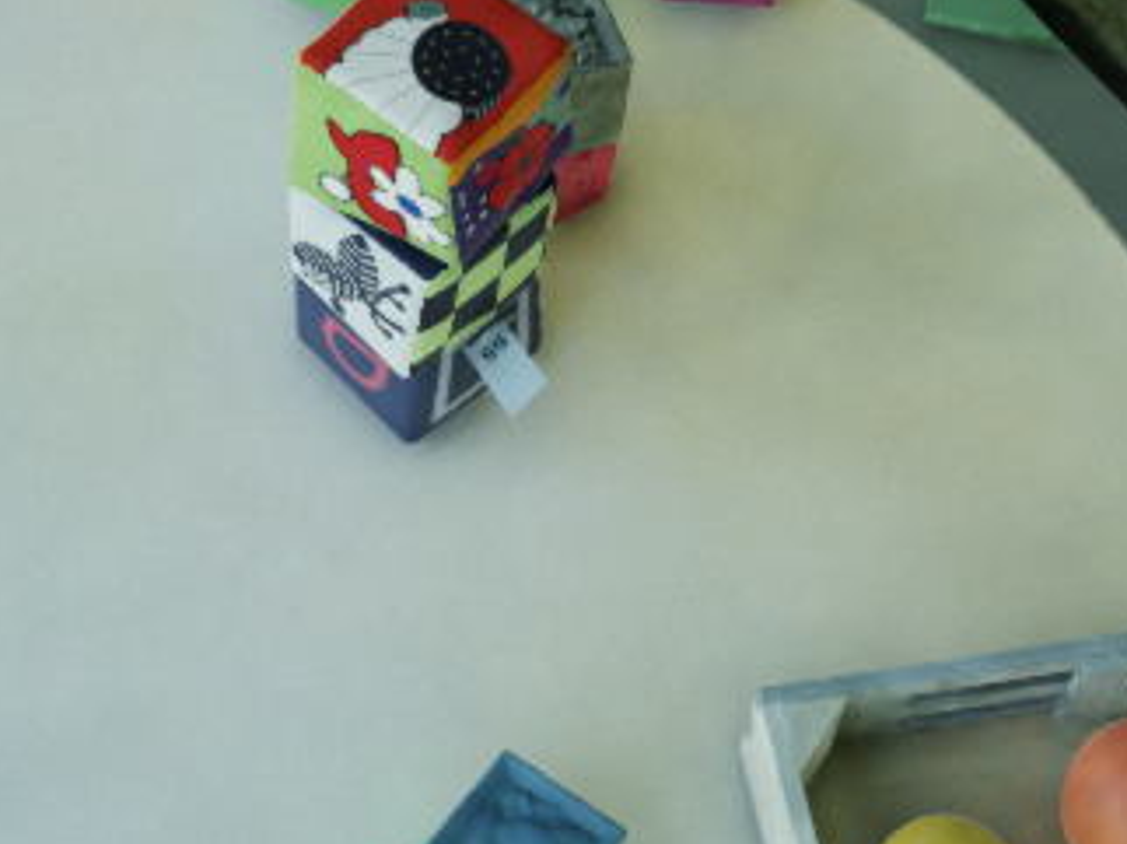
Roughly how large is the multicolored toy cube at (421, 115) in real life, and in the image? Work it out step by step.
Real span ~ 10.4 cm
Edges: (347, 213), (511, 0)
Span in pixels = sqrt((511 - 347)**2 + (213 - 0)**2) = 269 px
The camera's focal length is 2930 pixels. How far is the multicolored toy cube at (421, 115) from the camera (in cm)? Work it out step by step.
Distance = focal length * real span / span in pixels = 2930 * 10.4 / 269 = 113.3 cm
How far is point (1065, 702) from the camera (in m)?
1.197
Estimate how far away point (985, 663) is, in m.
1.165
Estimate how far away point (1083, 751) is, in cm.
115.2
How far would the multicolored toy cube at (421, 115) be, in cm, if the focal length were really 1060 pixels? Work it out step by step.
Distance = focal length * real span / span in pixels = 1060 * 10.4 / 269 = 41.0 cm
